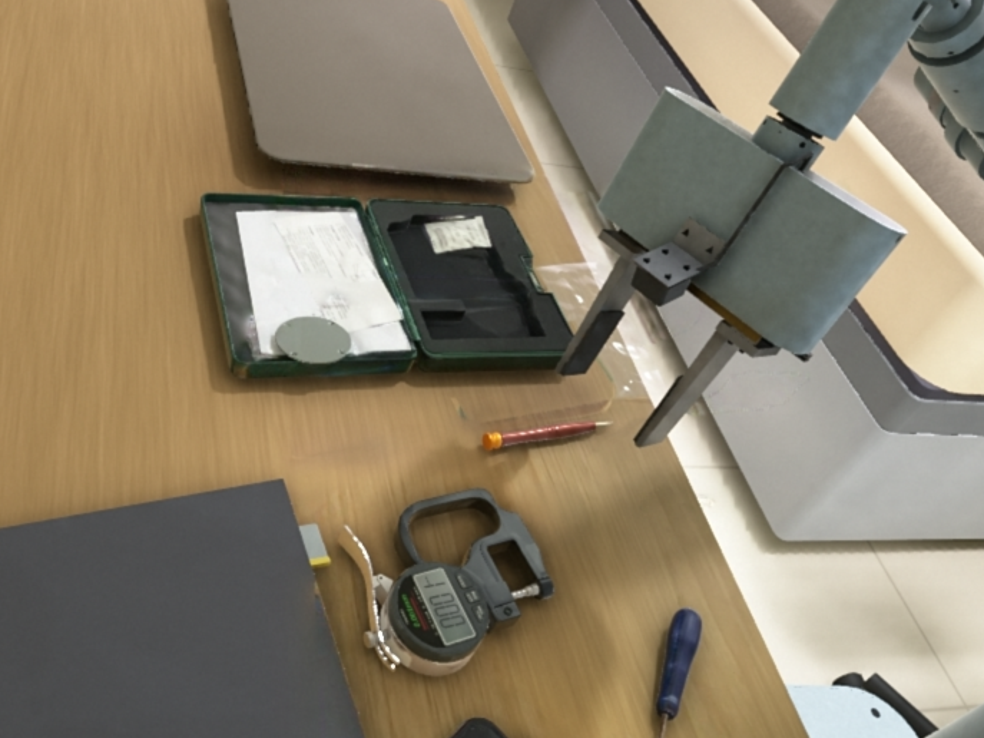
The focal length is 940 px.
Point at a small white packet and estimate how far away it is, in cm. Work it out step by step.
Position in the image: (476, 231)
Opposite edges: (430, 238), (486, 230)
Size in pixels = √((486 − 430)² + (238 − 230)²) = 57 px
Actual size ≈ 4.9 cm
Depth = focal length × actual size / size in pixels = 940 × 4.9 / 57 = 80.8 cm
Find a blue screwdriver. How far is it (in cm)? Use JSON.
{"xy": [669, 702], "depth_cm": 52.1}
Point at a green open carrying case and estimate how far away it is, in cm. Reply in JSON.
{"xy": [506, 298], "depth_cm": 74.6}
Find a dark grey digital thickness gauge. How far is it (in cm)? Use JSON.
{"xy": [451, 612], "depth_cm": 51.0}
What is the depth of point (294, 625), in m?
0.49
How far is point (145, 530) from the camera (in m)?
0.50
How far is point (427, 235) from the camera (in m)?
0.78
